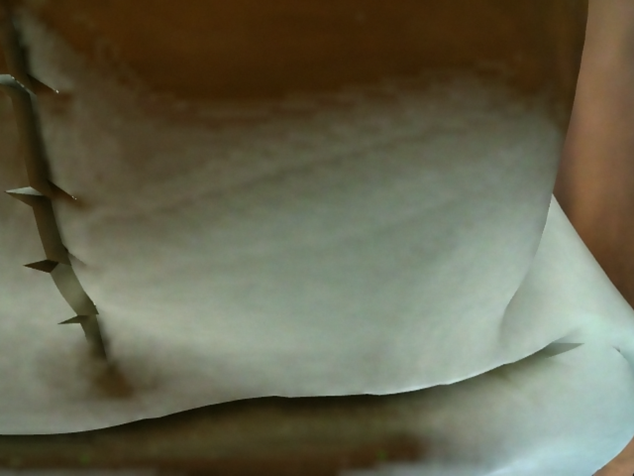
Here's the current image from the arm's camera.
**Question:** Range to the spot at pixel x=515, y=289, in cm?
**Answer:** 5.1 centimetres

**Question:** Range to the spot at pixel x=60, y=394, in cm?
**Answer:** 5.1 centimetres

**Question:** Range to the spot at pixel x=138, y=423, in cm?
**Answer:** 5.6 centimetres

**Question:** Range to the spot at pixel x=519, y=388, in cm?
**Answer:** 6.3 centimetres

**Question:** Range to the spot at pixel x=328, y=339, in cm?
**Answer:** 4.9 centimetres

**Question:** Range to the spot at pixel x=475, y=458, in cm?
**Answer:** 6.1 centimetres

